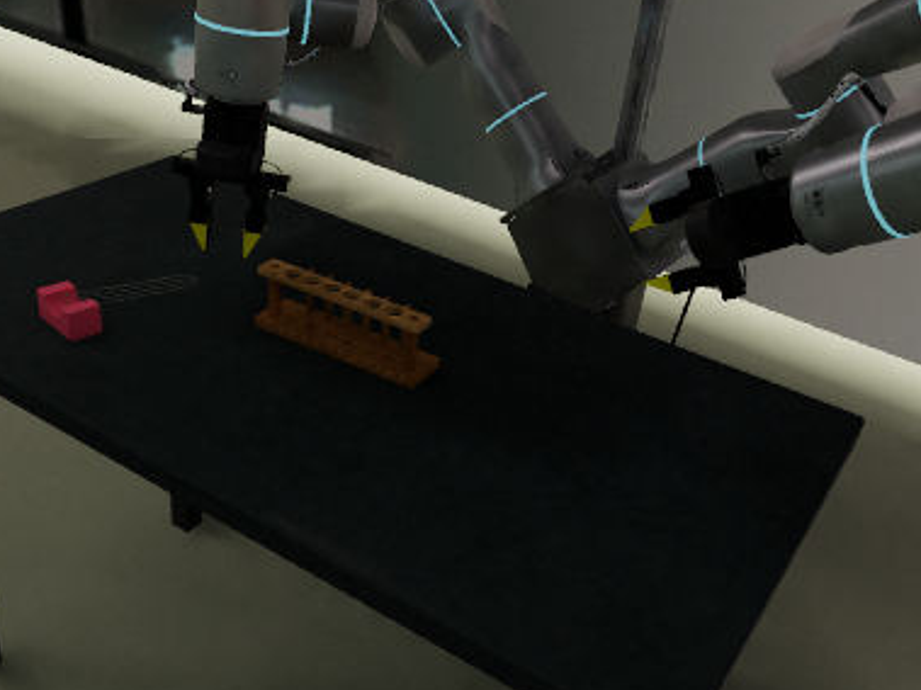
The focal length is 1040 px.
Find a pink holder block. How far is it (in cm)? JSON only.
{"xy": [69, 321], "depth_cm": 126.4}
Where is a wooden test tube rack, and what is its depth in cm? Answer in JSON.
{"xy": [341, 346], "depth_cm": 131.2}
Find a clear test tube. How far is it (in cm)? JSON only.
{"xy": [93, 295], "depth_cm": 130.9}
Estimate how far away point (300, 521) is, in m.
1.047
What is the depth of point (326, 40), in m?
1.247
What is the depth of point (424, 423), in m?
1.214
